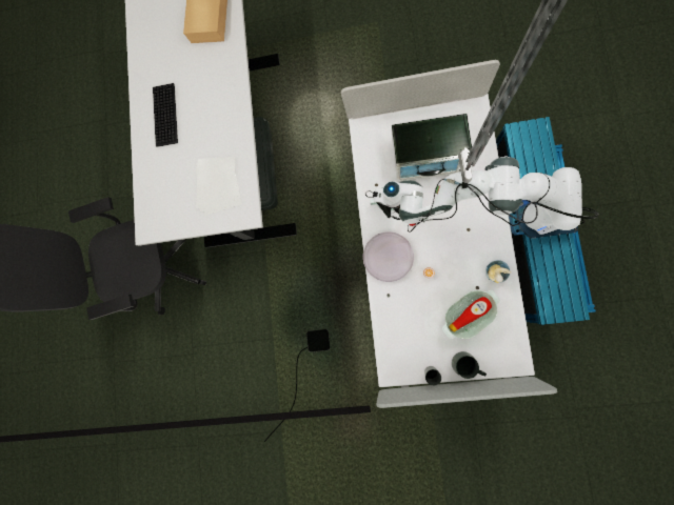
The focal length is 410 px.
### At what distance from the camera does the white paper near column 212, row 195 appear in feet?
7.2 feet

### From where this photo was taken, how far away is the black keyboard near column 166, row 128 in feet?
7.4 feet

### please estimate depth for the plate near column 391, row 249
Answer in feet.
7.1 feet

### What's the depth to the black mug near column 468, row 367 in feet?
6.7 feet

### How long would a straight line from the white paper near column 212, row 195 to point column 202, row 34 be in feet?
3.0 feet

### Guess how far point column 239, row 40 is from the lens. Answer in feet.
7.5 feet

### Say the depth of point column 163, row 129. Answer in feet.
7.4 feet

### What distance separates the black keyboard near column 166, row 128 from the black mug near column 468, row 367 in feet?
6.7 feet

